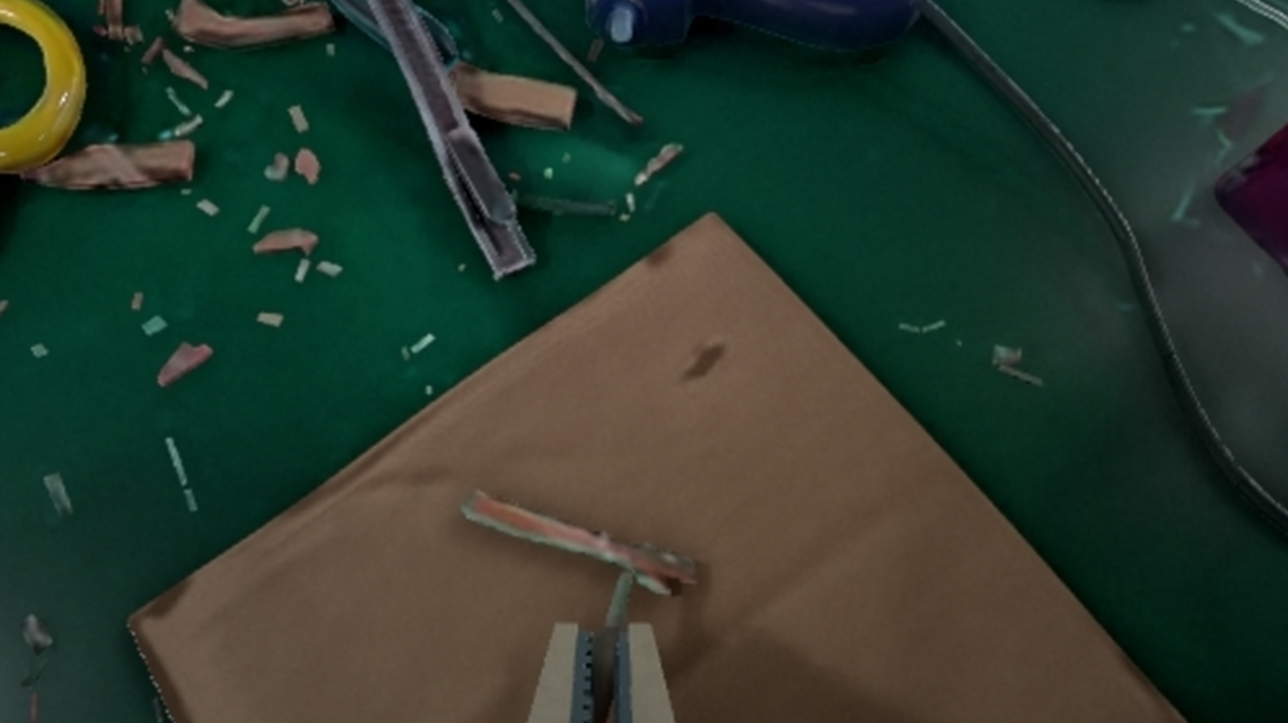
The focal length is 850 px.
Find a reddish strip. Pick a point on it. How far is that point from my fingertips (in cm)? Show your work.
Where the fingertips would meet: pixel (602, 682), depth: about 16.4 cm
Reddish strip: pixel (574, 540), depth: about 19.9 cm
Ahead = object depth - fingertip depth = 19.9 - 16.4 = 3.5 cm
Right of the fingertips: about -0.7 cm
Down from the fingertips: about -1.6 cm
Straight-line distance = sqrt(ahead^2 + right^2 + down^2) = sqrt(3.5^2 + (-0.7)^2 + (-1.6)^2) = 3.9 cm
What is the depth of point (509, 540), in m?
0.204
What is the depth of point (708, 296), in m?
0.233
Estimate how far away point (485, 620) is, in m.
0.195
